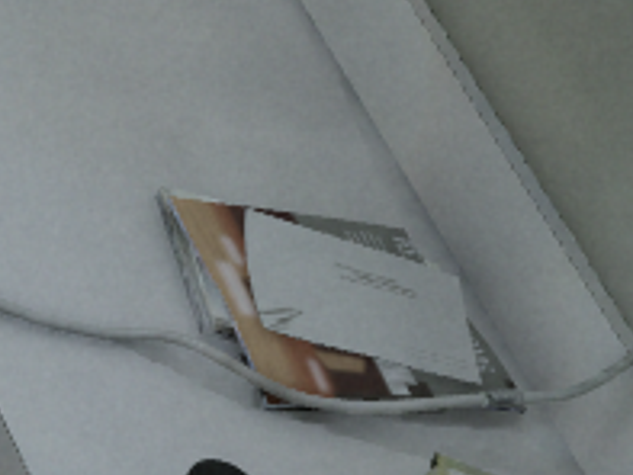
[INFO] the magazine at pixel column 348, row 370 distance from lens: 8.8 feet
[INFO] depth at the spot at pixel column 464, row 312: 9.3 feet
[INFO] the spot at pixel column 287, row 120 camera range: 9.8 feet
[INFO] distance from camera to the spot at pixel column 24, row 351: 8.3 feet
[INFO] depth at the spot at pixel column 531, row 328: 9.5 feet
